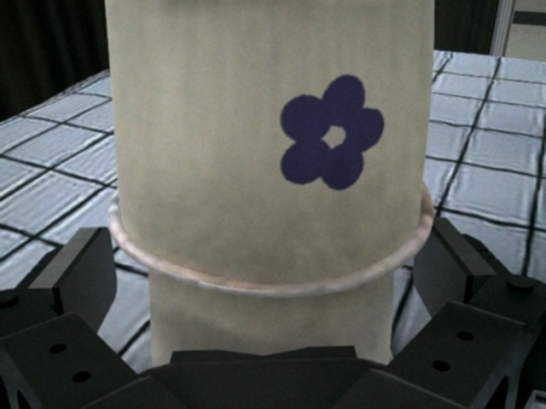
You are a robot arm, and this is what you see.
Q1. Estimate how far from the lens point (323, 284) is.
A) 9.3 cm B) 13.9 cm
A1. A)

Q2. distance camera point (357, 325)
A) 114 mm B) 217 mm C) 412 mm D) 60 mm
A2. A)

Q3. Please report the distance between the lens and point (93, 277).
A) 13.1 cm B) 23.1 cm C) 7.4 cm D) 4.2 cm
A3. A)

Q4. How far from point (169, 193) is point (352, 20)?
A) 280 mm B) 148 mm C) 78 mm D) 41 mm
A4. D)

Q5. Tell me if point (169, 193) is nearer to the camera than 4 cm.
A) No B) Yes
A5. A)

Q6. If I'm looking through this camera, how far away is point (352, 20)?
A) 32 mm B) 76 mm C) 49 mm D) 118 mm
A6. B)

